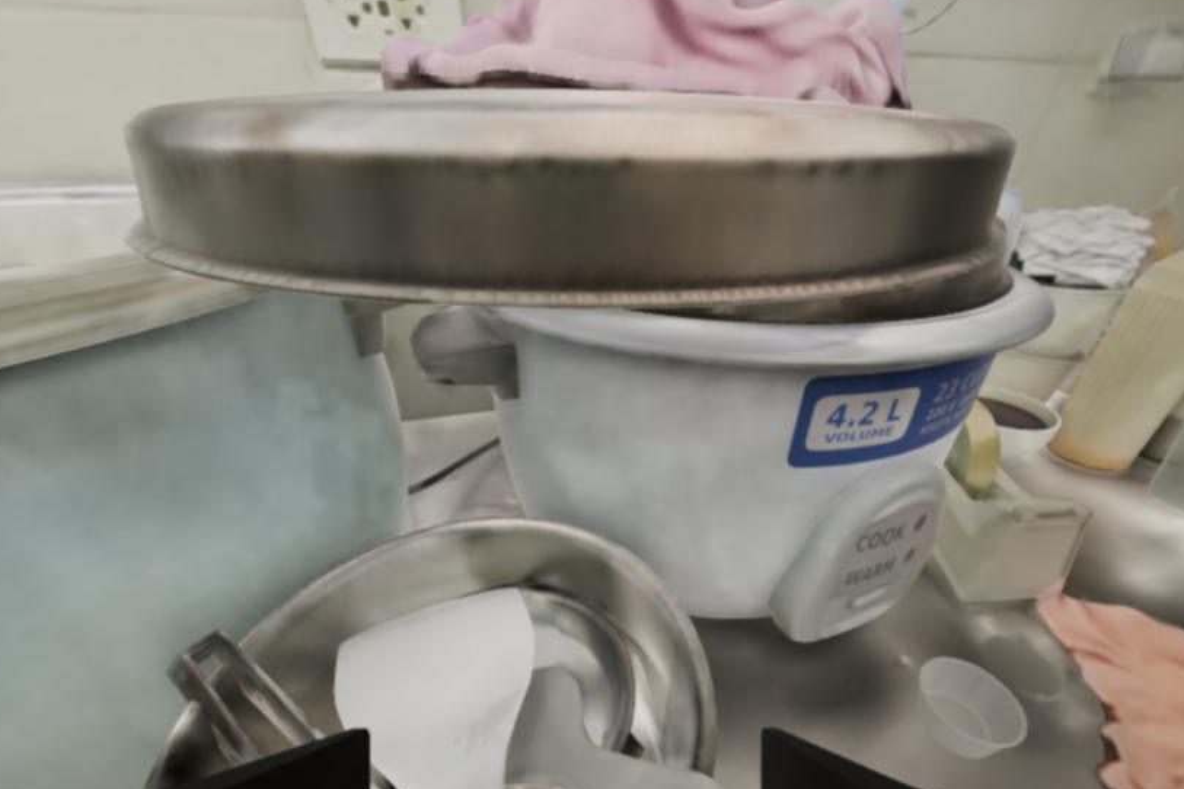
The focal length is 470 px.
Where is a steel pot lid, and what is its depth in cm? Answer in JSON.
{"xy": [720, 217], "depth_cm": 10.7}
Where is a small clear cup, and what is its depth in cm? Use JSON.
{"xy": [944, 703], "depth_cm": 28.9}
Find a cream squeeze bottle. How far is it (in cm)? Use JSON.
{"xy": [1177, 312], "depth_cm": 41.5}
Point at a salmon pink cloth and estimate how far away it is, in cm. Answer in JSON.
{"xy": [1178, 743], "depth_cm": 26.5}
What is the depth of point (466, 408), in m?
0.592
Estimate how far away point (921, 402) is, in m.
0.219
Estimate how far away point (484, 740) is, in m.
0.180
